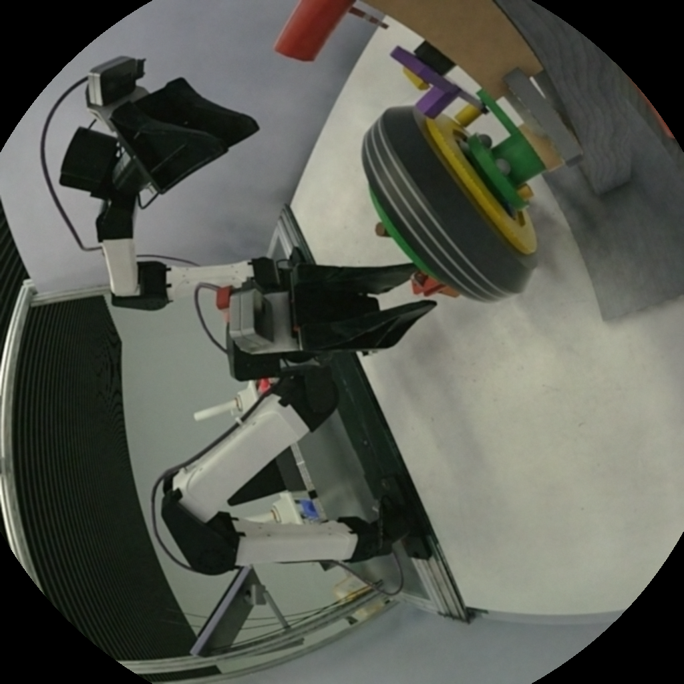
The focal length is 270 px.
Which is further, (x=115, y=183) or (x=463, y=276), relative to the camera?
(x=115, y=183)

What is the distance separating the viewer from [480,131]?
0.241m

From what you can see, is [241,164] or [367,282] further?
[241,164]

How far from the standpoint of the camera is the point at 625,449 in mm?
150

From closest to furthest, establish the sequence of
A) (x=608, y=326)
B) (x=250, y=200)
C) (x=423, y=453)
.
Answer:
(x=608, y=326)
(x=423, y=453)
(x=250, y=200)

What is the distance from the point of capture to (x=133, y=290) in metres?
0.401

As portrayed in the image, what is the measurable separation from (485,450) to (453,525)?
16.9 cm

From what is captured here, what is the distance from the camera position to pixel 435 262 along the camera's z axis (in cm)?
13.4

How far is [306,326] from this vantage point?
23.0 centimetres

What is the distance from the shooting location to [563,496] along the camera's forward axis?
0.208m

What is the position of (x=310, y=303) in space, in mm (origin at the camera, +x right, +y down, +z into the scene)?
(-30, -37, 254)

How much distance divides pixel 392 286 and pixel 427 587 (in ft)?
2.077

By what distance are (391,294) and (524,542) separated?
44.5 centimetres

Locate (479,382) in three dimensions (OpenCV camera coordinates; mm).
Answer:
(178, 52, 315)

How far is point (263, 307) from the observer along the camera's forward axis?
0.824 feet

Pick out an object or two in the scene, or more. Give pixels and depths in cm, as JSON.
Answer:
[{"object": "red lever", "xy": [302, 47], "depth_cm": 4.9}, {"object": "tyre", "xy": [397, 140], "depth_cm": 11.2}, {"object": "green flanged hub", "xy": [500, 167], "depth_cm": 11.5}]

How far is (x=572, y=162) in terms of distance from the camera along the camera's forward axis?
0.224 ft

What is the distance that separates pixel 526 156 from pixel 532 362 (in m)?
0.222
